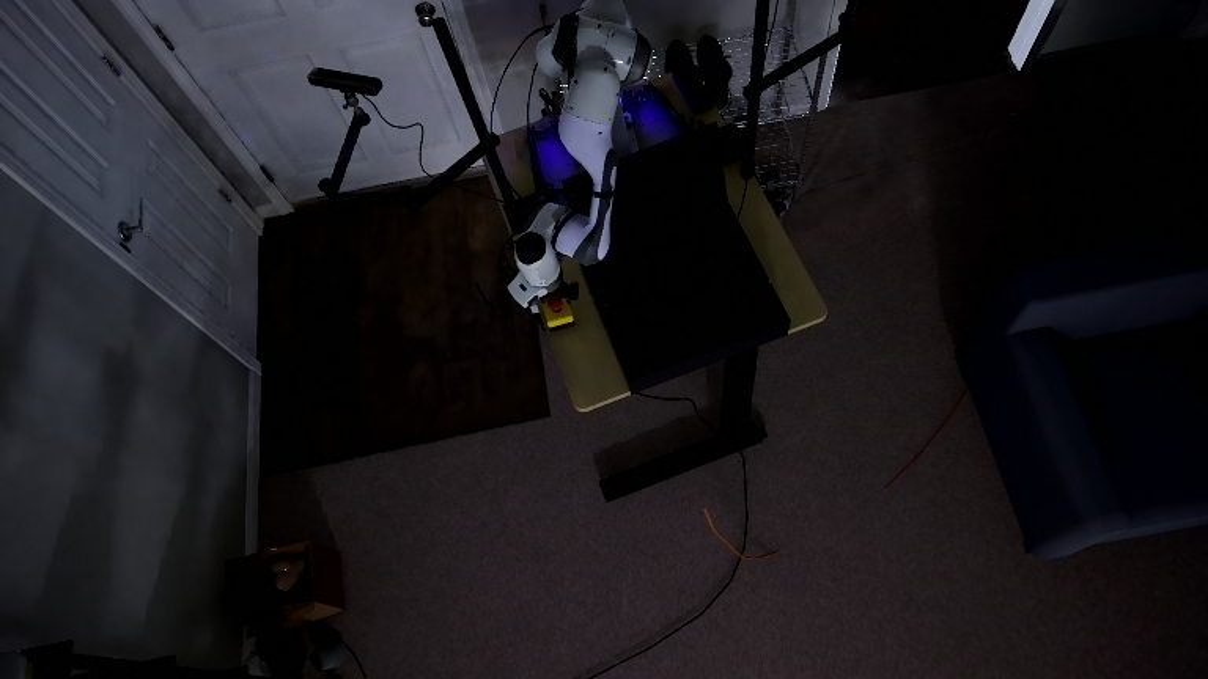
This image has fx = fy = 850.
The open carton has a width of 0.38 m.
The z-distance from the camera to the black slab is 2.06 m.
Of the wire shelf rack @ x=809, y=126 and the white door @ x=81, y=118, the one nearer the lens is the white door.
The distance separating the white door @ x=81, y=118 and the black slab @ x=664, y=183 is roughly 1.83 m.
